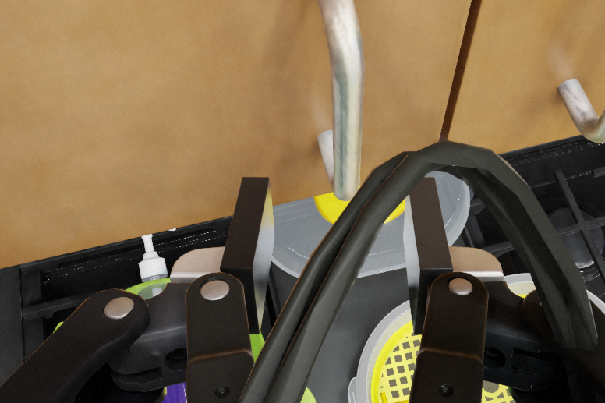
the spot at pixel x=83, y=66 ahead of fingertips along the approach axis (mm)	40
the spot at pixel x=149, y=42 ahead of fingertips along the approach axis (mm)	42
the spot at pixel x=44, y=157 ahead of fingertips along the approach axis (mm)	53
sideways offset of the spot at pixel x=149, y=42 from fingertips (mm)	left 57
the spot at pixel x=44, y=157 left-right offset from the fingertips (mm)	left 105
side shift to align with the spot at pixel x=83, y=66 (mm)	left 78
